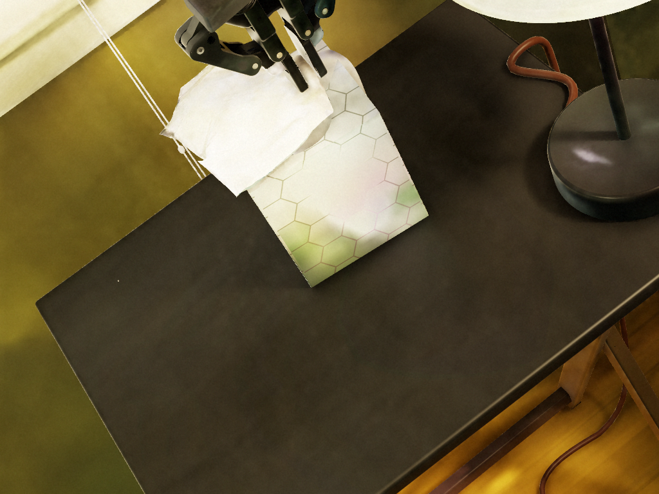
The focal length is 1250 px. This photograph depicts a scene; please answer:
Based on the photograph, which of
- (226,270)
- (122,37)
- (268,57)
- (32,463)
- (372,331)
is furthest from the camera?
(32,463)

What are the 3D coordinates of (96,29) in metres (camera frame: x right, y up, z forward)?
(-0.203, 0.189, 1.082)

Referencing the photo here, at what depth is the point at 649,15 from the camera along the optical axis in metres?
1.490

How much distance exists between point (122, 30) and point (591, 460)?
31.90 inches

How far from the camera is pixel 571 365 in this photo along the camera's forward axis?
138.3 cm

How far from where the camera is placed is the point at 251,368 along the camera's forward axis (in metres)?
0.966

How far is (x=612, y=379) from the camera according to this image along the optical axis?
1599mm

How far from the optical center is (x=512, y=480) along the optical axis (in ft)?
5.138

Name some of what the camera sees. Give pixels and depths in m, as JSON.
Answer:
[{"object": "reddish cord", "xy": [526, 72], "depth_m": 1.039}, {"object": "crumpled tissue", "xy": [216, 120], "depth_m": 0.926}]

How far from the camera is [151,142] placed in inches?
47.35

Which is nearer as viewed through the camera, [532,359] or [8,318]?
[532,359]

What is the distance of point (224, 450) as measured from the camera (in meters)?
0.931

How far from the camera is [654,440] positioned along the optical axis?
1.532 meters

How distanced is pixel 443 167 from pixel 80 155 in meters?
0.359

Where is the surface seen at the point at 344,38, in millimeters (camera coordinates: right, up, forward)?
(15, 211, 1257)

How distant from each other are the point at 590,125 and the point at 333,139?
0.205 metres

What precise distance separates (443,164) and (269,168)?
0.194 meters

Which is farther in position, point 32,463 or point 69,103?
point 32,463
